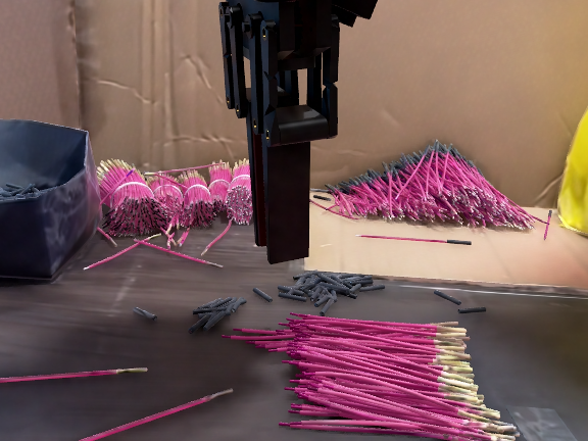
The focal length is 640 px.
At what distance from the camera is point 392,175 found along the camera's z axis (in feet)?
2.145

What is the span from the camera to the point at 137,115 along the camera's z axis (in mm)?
681

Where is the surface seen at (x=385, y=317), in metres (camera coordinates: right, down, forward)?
(0.059, 0.063, 0.416)

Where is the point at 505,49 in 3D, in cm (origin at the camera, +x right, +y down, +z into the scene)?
(21.0, -17.0, 63.8)

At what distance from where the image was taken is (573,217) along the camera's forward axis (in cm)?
59.9

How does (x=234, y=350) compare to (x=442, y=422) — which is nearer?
(x=442, y=422)

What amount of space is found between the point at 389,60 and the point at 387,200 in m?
0.152

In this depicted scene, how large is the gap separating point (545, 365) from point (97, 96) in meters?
0.514

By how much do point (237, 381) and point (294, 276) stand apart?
0.452 ft

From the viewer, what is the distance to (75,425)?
0.976 ft

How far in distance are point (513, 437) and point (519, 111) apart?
0.428 metres

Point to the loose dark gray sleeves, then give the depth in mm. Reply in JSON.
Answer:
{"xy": [348, 281], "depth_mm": 460}

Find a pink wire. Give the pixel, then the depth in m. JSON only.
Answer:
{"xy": [162, 413], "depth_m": 0.304}

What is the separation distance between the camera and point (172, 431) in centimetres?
29.6

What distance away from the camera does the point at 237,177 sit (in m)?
0.615

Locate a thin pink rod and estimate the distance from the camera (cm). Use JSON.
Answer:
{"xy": [464, 355], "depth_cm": 33.3}

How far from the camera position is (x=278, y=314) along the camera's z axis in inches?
16.29

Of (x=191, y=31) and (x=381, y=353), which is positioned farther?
(x=191, y=31)

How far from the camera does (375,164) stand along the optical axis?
2.224ft

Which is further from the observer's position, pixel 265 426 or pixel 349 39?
pixel 349 39
